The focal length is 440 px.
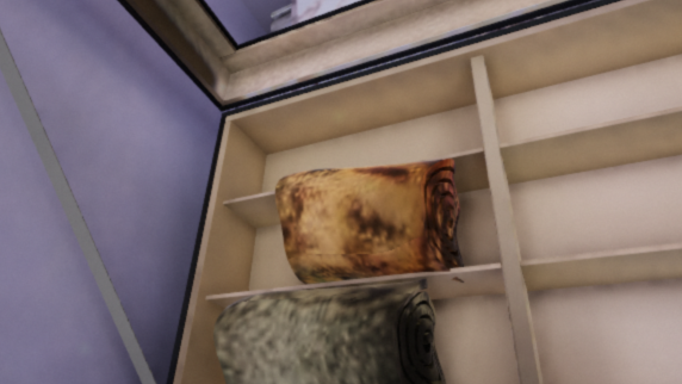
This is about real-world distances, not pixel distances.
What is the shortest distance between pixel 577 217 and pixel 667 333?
0.060 meters

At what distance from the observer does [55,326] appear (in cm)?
19.5

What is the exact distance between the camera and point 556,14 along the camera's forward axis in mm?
222

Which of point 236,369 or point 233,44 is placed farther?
point 233,44

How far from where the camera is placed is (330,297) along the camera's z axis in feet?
0.620

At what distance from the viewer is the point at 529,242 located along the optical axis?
0.219 m

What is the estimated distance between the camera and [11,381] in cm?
17.3

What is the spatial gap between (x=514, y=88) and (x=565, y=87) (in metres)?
0.027

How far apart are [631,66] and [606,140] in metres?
0.070

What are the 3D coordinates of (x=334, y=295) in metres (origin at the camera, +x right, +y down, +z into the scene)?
(-0.003, 0.044, 0.190)

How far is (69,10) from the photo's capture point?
10.01 inches

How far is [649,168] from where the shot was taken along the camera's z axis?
8.35 inches

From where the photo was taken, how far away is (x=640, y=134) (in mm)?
196

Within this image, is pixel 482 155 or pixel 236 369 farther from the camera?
pixel 482 155

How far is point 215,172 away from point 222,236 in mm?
41

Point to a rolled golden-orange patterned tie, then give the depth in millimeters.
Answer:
(363, 200), 190 millimeters

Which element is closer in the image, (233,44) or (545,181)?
(545,181)

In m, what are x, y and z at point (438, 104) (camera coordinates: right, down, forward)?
(0.060, -0.054, 0.272)
